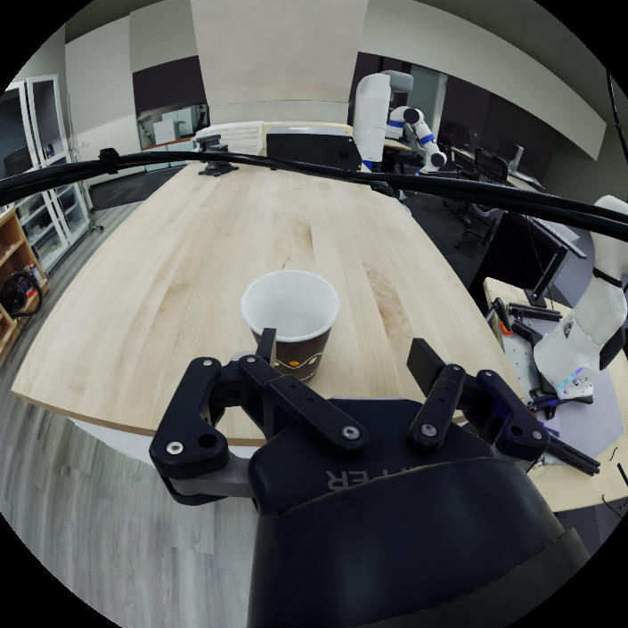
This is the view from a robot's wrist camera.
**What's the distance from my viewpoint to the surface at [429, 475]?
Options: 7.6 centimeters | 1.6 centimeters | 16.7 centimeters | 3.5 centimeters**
3.5 centimeters

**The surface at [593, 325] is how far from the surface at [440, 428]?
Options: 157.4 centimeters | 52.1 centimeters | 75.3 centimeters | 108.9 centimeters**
52.1 centimeters

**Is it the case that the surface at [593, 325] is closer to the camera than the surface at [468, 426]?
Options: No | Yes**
Yes

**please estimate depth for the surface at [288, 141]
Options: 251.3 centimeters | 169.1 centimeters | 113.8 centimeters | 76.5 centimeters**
76.5 centimeters

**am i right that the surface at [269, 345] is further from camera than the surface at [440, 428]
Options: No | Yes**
Yes

